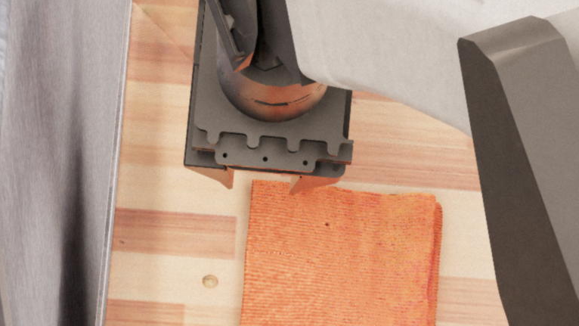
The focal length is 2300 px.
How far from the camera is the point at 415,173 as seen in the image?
4.236 feet

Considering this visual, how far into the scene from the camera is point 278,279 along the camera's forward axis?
1.231 meters

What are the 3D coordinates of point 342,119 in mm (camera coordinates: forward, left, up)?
(1144, -26, 22)

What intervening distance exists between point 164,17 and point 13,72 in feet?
1.096

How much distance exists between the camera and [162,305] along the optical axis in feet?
4.002

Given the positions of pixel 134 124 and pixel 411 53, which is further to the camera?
pixel 134 124

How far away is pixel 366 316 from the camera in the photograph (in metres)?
1.220

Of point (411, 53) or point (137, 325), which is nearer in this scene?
point (411, 53)

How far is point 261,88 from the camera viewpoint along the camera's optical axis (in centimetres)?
105.4

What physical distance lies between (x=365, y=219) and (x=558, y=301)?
0.493 m

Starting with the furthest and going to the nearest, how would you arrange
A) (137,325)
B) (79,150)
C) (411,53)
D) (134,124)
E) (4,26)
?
(79,150) → (134,124) → (137,325) → (4,26) → (411,53)

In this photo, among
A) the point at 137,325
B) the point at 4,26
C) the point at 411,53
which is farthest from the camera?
the point at 137,325

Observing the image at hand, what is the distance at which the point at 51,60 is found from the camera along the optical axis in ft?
3.983

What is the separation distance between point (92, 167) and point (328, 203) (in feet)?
0.953

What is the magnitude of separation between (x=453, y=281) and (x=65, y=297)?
0.219m

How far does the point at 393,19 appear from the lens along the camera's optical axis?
881 mm

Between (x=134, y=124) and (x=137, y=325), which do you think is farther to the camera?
(x=134, y=124)

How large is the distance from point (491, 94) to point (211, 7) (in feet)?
0.887

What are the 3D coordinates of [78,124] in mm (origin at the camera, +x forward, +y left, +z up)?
(1399, 128, 23)

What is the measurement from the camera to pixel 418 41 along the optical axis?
0.866 meters

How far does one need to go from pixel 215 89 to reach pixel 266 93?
0.284 ft

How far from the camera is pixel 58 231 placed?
125.0cm

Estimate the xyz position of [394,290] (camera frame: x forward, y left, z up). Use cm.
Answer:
(123.2, -5.6, -6.8)
